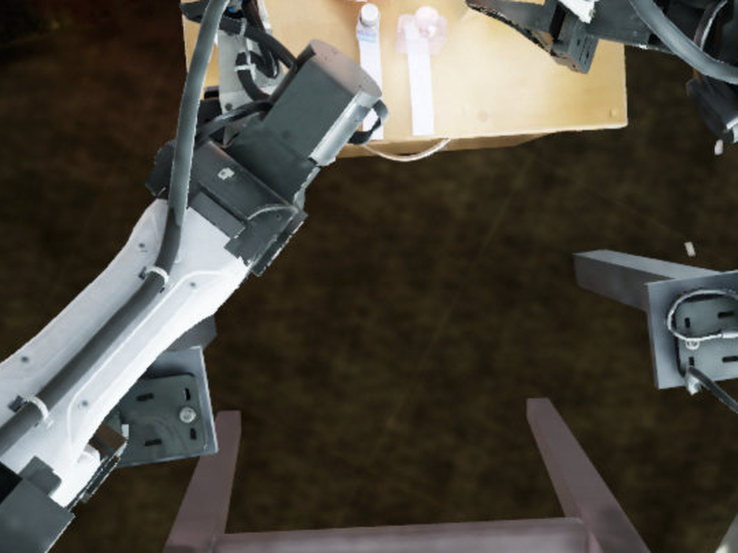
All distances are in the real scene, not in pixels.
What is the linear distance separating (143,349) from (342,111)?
0.193 meters

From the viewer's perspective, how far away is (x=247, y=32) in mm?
624

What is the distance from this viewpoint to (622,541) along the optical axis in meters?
1.002

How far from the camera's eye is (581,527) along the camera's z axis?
3.435ft

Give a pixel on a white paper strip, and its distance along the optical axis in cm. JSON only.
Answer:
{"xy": [418, 86], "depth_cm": 79.1}

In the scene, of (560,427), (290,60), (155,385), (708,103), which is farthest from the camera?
(560,427)

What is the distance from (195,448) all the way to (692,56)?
0.509 m

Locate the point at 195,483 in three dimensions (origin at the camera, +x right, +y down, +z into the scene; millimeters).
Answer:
(-223, 267, 1183)

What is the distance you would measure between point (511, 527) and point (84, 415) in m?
0.734

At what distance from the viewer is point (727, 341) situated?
797 millimetres

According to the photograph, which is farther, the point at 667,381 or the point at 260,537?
the point at 260,537

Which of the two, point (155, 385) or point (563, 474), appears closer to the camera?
point (155, 385)

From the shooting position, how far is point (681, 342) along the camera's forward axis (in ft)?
2.613

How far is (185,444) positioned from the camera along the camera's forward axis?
0.794 metres

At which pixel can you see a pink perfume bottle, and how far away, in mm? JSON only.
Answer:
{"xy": [404, 23], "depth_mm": 716}

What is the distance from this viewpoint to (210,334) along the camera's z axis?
1.369m

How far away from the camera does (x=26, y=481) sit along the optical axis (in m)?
0.382

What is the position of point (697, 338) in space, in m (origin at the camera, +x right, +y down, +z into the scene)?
(0.284, 0.054, 0.784)

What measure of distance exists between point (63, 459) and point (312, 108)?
256 millimetres
